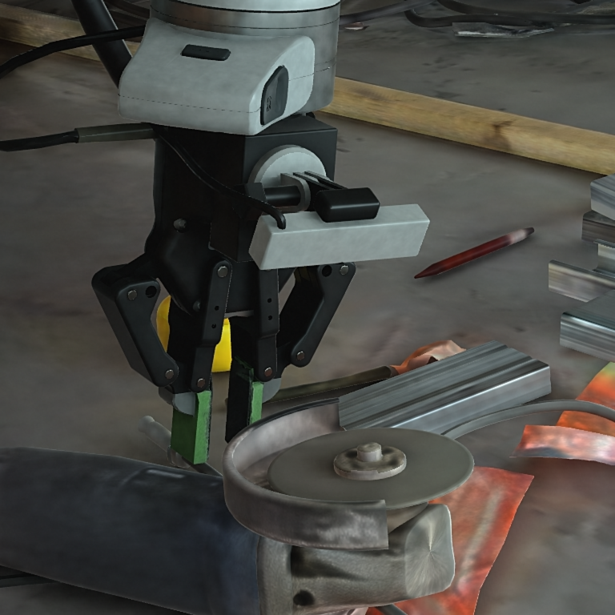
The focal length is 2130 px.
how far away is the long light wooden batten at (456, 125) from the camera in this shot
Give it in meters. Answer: Its depth is about 1.534 meters.
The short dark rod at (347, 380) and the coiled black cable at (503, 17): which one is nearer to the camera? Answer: The short dark rod is nearer.
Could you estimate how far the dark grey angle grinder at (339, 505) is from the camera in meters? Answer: 0.824 meters.
